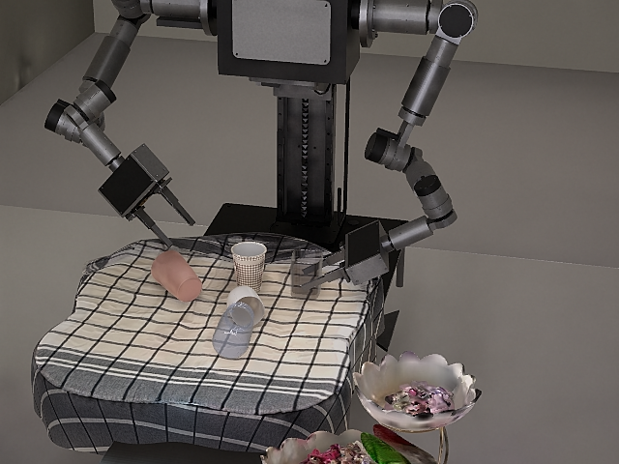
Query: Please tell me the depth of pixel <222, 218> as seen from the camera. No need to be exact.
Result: Along the camera's viewing axis, pixel <222, 218> is 3.5 metres out.
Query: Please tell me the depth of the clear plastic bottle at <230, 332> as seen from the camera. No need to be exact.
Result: Along the camera's viewing axis, the clear plastic bottle at <230, 332> is 2.5 metres out.
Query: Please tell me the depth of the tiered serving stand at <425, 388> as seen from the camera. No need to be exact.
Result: Along the camera's viewing axis, the tiered serving stand at <425, 388> is 2.2 metres out.
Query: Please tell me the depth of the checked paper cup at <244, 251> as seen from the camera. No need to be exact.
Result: Along the camera's viewing axis, the checked paper cup at <244, 251> is 2.8 metres out.
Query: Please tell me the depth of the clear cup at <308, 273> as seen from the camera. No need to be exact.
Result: Along the camera's viewing axis, the clear cup at <308, 273> is 2.8 metres out.
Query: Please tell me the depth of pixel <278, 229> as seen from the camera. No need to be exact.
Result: Along the camera's viewing axis, pixel <278, 229> is 3.4 metres out.
